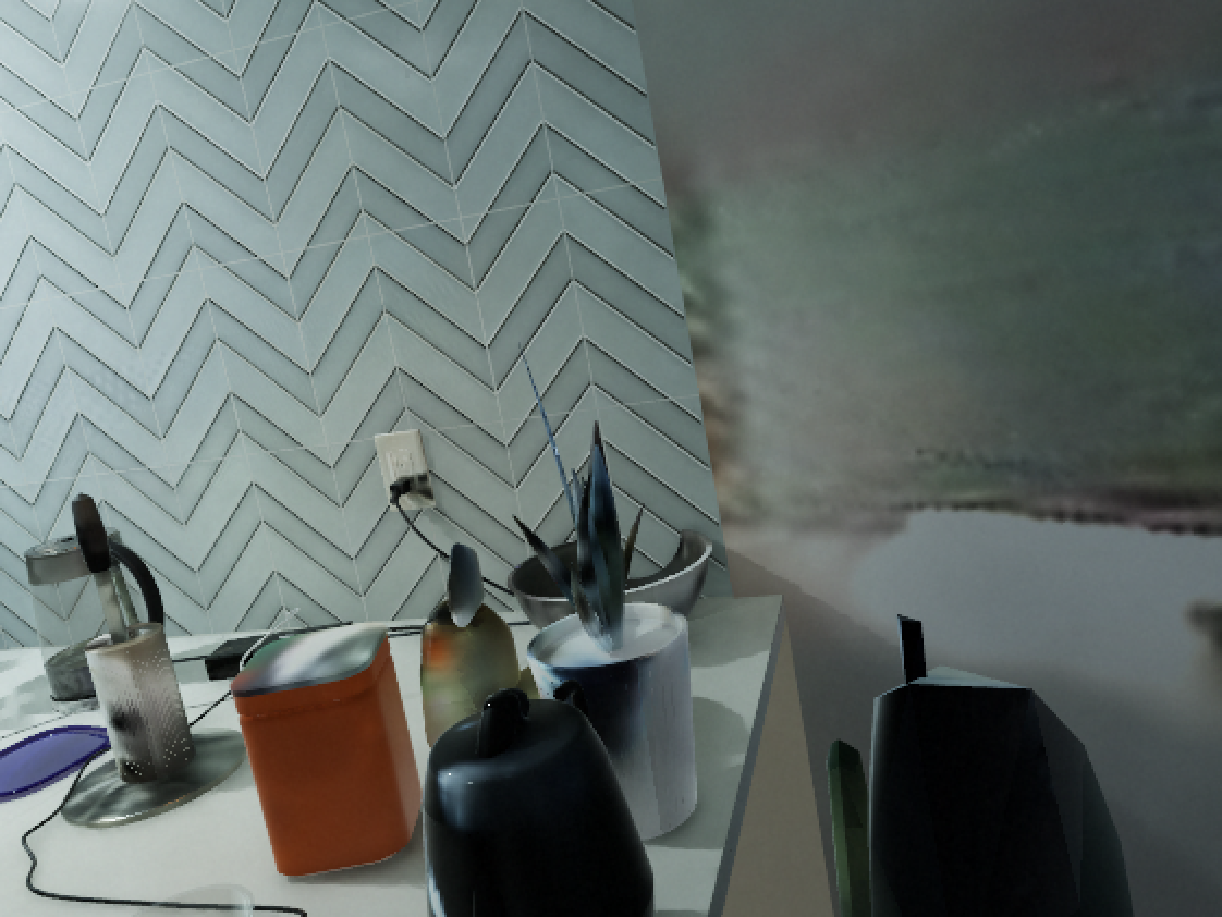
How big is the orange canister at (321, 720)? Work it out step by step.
Real size ≈ 22.0 cm
Edge pixels: (303, 634), (354, 866)
Size in the image = √((354 − 303)² + (866 − 634)²) = 238 px
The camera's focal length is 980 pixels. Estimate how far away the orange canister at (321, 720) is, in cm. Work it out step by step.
Depth = focal length × real size ÷ size in the image = 980 × 22.0 ÷ 238 = 90.6 cm
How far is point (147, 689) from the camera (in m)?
1.11
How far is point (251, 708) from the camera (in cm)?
87.6
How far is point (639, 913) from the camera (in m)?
0.67
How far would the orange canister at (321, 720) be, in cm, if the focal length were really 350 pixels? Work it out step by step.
Depth = focal length × real size ÷ size in the image = 350 × 22.0 ÷ 238 = 32.4 cm
